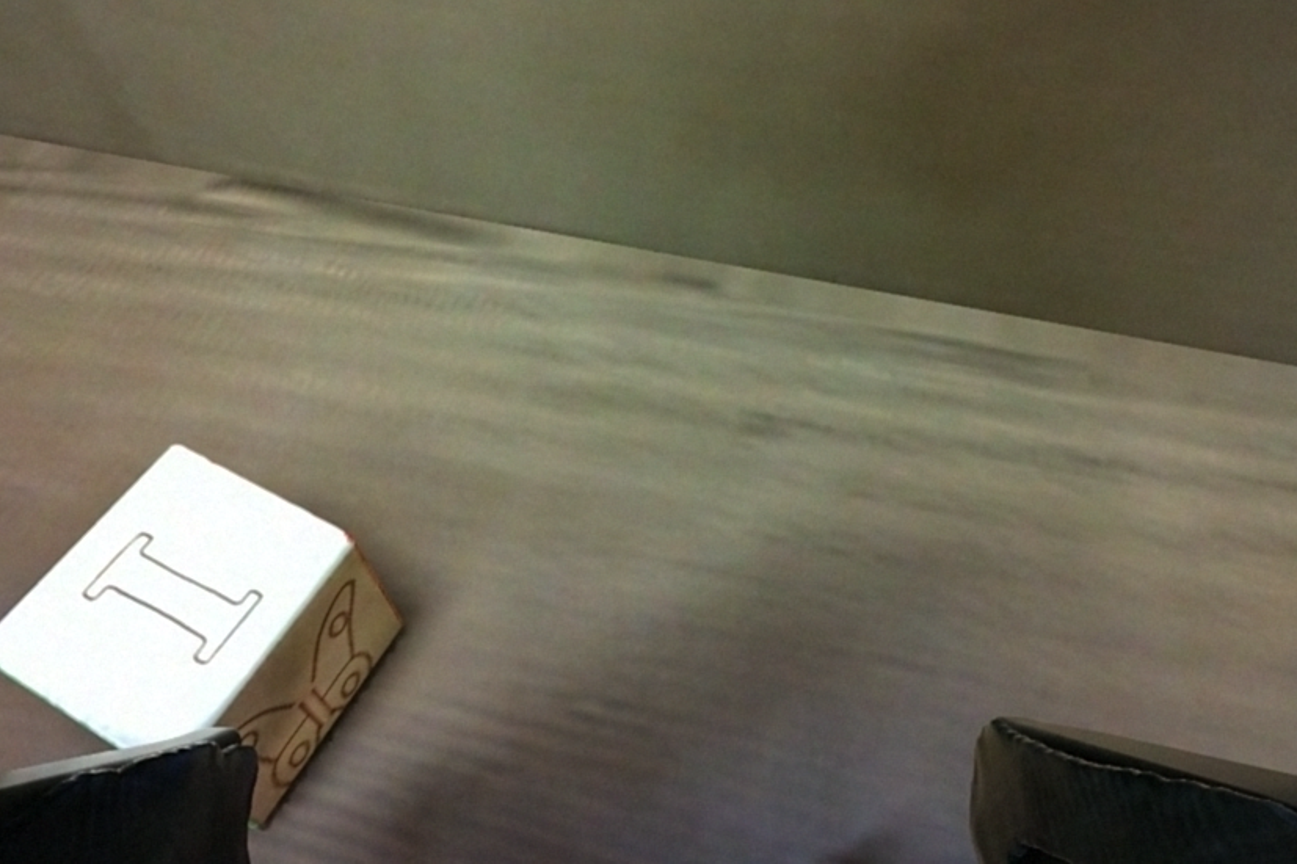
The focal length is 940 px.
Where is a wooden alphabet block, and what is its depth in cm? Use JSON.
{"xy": [234, 621], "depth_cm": 10.5}
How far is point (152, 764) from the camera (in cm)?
6.8
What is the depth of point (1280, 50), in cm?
12.6
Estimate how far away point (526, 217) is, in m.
0.187
